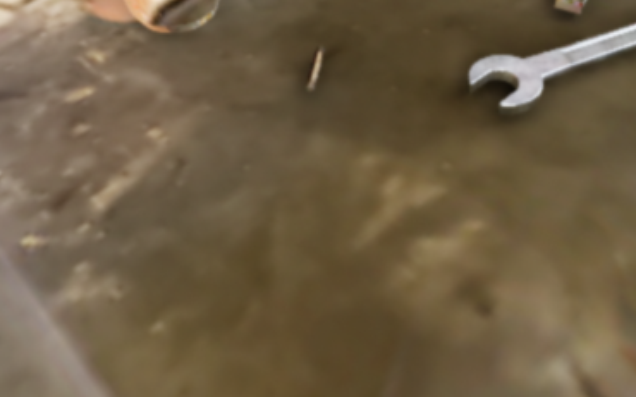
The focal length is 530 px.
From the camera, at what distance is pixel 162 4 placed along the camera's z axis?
0.289 metres

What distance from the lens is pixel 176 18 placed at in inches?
11.64

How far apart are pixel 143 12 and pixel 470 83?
173mm

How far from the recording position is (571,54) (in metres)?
0.259

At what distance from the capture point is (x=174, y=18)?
0.970 ft

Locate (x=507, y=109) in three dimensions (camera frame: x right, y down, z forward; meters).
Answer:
(0.089, -0.042, 0.241)

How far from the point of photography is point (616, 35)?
264mm

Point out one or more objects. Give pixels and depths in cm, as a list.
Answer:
- silver open end wrench (573, 57): 25.7 cm

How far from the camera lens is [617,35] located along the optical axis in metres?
0.264

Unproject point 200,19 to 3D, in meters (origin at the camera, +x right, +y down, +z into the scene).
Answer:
(-0.062, -0.096, 0.303)

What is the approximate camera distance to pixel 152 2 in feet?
0.946

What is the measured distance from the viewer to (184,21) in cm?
29.8

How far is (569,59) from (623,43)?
0.107 ft
